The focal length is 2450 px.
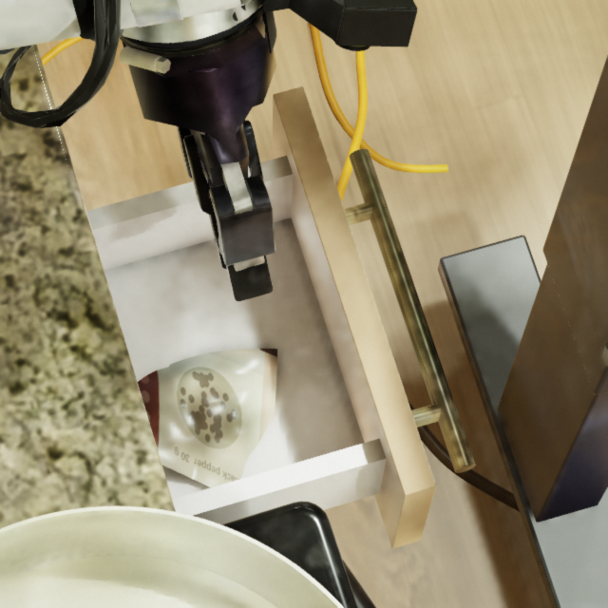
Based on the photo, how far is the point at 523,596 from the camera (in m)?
2.136

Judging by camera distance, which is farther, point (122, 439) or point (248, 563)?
point (122, 439)

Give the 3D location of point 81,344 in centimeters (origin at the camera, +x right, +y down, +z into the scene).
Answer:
(-12.0, 2.2, 131.7)

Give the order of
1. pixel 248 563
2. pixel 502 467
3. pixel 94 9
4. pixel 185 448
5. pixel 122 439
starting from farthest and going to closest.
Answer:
1. pixel 502 467
2. pixel 185 448
3. pixel 122 439
4. pixel 248 563
5. pixel 94 9

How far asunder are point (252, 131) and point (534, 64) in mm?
1100

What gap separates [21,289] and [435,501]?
89.6 centimetres

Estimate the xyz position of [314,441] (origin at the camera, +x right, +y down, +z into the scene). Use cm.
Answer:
(0.6, 8.0, 142.1)

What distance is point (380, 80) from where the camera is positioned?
90.13 inches

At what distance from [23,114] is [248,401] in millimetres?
374

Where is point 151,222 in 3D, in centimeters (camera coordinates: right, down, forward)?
(-8.7, -4.7, 140.2)

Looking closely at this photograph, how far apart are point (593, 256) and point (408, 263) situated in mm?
678

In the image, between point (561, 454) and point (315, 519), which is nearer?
point (315, 519)

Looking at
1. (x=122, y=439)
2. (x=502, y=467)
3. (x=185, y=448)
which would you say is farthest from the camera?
(x=502, y=467)

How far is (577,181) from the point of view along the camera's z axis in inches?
60.91

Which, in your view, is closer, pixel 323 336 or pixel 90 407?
pixel 90 407

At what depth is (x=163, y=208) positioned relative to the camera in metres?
1.390

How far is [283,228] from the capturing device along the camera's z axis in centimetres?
146.3

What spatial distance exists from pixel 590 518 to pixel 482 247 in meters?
0.255

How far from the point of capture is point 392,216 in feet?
7.370

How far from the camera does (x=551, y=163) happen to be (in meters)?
2.266

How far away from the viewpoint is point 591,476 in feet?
6.339

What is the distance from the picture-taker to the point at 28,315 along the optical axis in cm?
132.2

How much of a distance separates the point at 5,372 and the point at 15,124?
0.472ft
